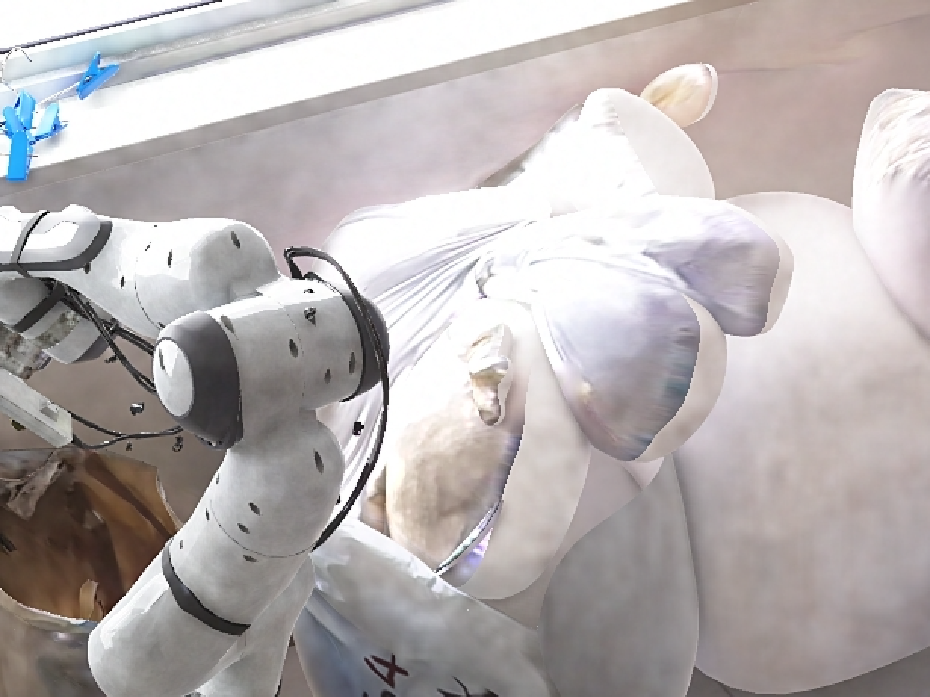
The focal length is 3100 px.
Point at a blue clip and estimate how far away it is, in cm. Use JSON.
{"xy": [18, 156], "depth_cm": 335.2}
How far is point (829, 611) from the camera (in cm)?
347.1
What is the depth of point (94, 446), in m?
3.17
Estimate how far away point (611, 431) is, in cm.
326.4
